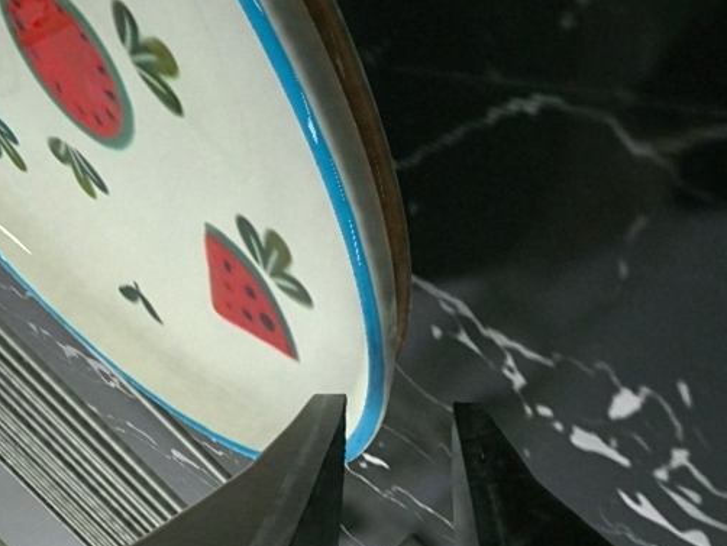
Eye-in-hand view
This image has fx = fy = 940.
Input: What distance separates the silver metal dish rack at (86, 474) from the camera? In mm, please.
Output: 408mm.
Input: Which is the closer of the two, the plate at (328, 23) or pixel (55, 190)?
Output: The plate at (328, 23).
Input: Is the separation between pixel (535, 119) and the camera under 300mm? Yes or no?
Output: Yes.
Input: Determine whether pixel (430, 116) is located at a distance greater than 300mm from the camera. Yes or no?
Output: No.
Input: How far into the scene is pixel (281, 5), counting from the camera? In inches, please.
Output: 4.4in.
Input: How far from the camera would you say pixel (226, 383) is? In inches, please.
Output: 9.5in.
